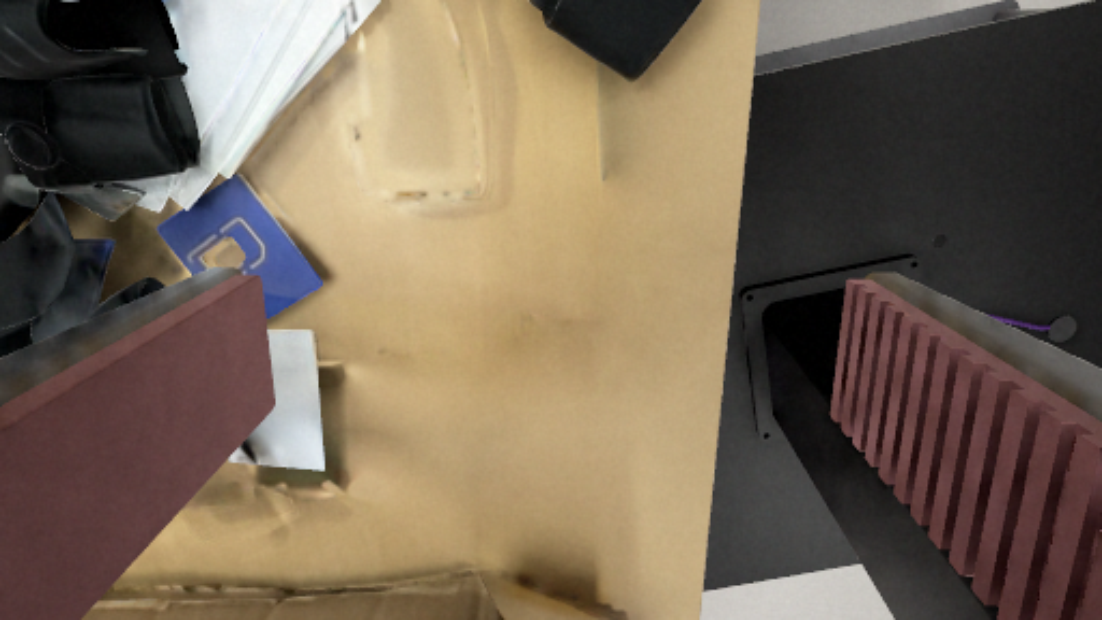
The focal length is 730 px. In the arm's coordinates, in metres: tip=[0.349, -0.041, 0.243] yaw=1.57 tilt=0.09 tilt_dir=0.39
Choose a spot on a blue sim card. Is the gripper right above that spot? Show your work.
Blue sim card: at (190, 227)
Spot straight below the gripper: (544, 148)
Offset right in the picture ≈ -0.131 m
Offset up in the picture ≈ -0.028 m
Picture right, in the arm's axes = (cos(yaw), sin(yaw)) = (cos(1.57), sin(1.57)) = (0.001, 1.000)
Picture up, in the arm's axes = (-sin(yaw), cos(yaw)) = (-1.000, 0.001)
Move = offset right × picture right + offset up × picture up = -0.131 × (0.001, 1.000) + (-0.028) × (-1.000, 0.001) = (0.028, -0.131) m
New position = tip + move = (0.349, -0.041) + (0.028, -0.131) = (0.377, -0.172) m
Distance to move = √(0.028² + (-0.131)²) = 0.134 m
Lined up (within 0.02 m)? 0.134 ≥ 0.02, so no
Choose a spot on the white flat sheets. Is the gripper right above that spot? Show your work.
White flat sheets: at (345, 26)
Spot straight below the gripper: (544, 148)
Offset right in the picture ≈ -0.065 m
Offset up in the picture ≈ 0.041 m
Picture right, in the arm's axes = (cos(yaw), sin(yaw)) = (cos(1.57), sin(1.57)) = (0.001, 1.000)
Picture up, in the arm's axes = (-sin(yaw), cos(yaw)) = (-1.000, 0.001)
Move = offset right × picture right + offset up × picture up = -0.065 × (0.001, 1.000) + 0.041 × (-1.000, 0.001) = (-0.041, -0.065) m
New position = tip + move = (0.349, -0.041) + (-0.041, -0.065) = (0.308, -0.106) m
Distance to move = √((-0.041)² + (-0.065)²) = 0.077 m
Lined up (within 0.02 m)? 0.077 ≥ 0.02, so no
